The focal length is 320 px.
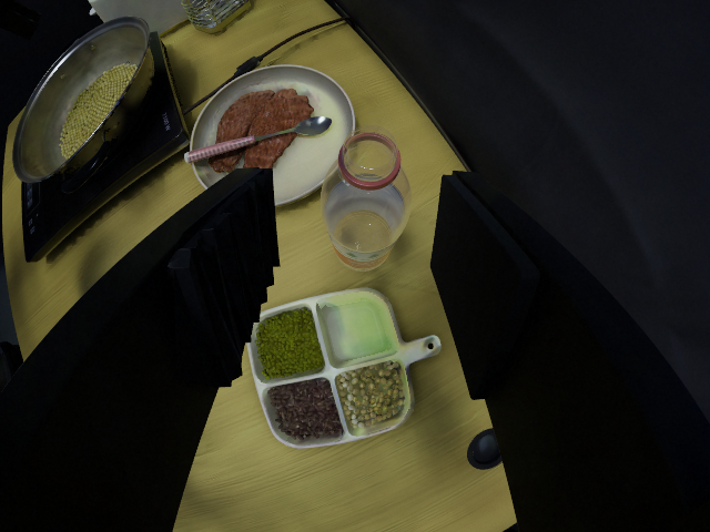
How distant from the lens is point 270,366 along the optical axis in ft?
1.096

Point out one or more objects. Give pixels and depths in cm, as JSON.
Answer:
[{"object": "silver steel pot", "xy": [110, 38], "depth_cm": 30.6}, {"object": "pink handled spoon", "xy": [314, 123], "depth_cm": 37.8}, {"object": "white divided dish", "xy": [345, 324], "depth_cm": 35.0}, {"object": "clear bottle", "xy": [372, 231], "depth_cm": 18.9}, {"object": "dark power cord", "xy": [245, 67], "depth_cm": 36.6}, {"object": "red brown meat slice", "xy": [284, 109], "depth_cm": 36.9}]

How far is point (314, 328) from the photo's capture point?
34.4 cm

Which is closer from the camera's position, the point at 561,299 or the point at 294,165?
the point at 561,299

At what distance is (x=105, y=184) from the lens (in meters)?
0.326

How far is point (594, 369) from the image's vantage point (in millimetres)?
24

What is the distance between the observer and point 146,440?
29 mm

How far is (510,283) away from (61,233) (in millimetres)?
542

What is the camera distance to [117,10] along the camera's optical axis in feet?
1.009

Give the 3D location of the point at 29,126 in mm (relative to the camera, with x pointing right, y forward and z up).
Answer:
(-517, 278, 221)

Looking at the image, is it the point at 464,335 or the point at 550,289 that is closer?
the point at 550,289

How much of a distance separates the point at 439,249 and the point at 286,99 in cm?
37.9

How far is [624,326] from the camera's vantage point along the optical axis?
25mm

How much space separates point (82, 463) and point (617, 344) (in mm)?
52

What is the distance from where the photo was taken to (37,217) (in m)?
0.322

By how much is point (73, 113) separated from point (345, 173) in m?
0.542

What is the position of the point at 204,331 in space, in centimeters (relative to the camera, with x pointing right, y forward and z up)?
(-2.2, 4.3, -1.0)

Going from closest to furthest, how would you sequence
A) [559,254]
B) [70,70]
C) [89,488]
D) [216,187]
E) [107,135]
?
1. [89,488]
2. [559,254]
3. [216,187]
4. [107,135]
5. [70,70]
